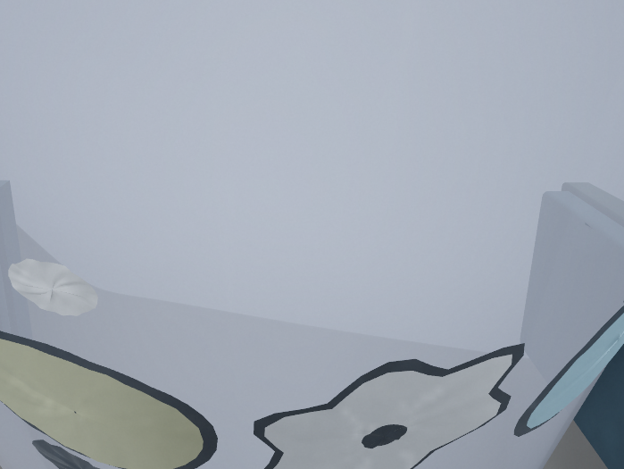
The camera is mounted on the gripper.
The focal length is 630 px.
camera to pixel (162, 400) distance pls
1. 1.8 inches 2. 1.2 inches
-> 2. 1.2 inches
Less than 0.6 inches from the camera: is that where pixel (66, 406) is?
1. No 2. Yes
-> 1. No
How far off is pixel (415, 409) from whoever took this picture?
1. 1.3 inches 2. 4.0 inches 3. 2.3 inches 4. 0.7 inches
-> 1. 1.3 inches
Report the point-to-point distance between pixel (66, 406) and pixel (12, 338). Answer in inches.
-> 0.2 inches
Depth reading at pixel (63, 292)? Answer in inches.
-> 1.1 inches
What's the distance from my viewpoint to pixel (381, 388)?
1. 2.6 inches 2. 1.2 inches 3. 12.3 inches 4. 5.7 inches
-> 2. 1.2 inches
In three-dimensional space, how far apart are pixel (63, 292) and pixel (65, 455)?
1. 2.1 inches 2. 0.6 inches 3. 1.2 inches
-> 2. 0.6 inches
